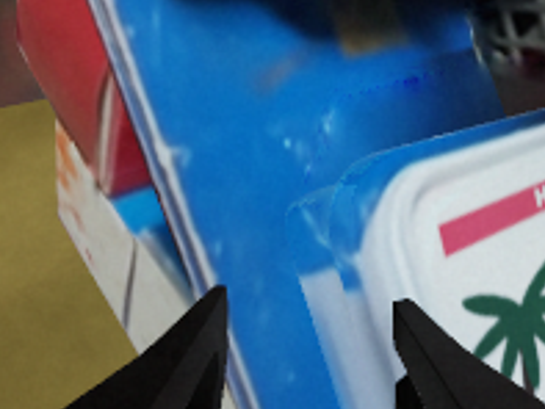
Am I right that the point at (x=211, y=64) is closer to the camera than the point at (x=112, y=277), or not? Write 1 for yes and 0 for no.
1

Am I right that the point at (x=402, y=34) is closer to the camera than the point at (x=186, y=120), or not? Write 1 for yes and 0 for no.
0

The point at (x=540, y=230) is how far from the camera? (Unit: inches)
4.5

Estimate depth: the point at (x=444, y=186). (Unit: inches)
4.0

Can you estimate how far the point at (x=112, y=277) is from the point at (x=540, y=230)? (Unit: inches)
6.3

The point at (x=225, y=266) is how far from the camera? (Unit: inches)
4.6

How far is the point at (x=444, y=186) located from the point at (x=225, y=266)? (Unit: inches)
2.2

